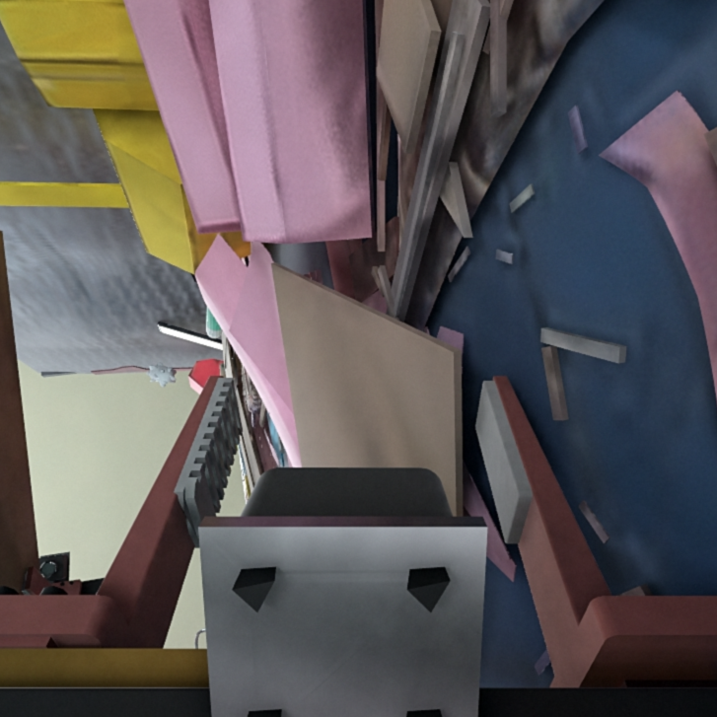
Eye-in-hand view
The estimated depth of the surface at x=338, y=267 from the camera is 29.1 centimeters.
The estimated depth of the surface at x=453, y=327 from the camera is 17.3 centimeters.
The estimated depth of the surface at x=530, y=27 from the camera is 11.2 centimeters.
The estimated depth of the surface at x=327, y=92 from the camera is 17.3 centimeters.
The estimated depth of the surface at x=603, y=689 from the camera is 6.5 centimeters.
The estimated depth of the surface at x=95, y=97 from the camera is 32.2 centimeters.
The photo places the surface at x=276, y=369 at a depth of 34.4 centimeters.
